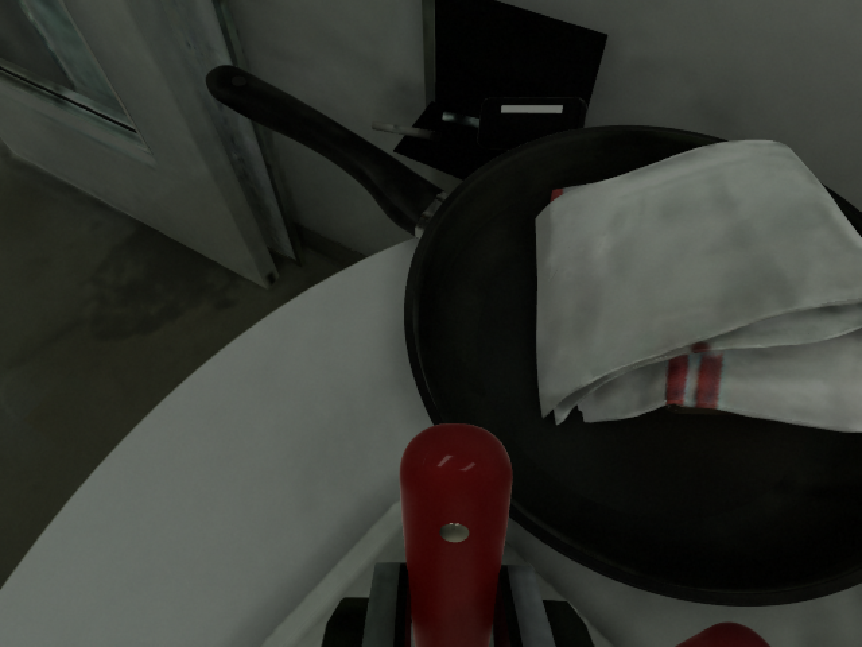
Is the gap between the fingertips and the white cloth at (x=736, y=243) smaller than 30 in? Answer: Yes
